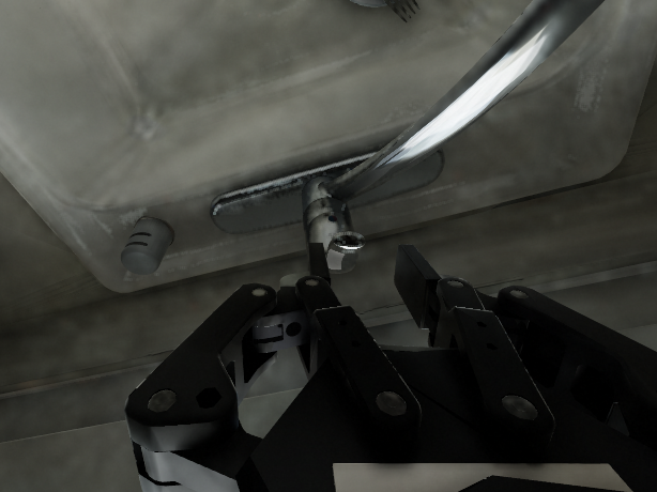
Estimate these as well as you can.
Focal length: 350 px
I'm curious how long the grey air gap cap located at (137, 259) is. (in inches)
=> approx. 2.7in
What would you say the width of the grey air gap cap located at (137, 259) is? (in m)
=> approx. 0.041m
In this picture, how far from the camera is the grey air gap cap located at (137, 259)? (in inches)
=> approx. 14.3in
